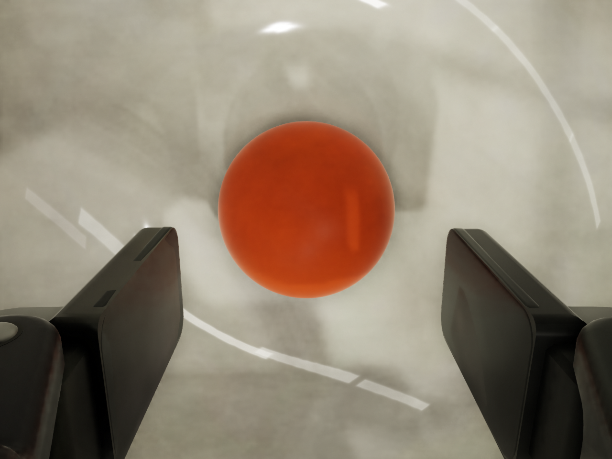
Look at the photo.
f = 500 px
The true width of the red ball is 3.7 cm.
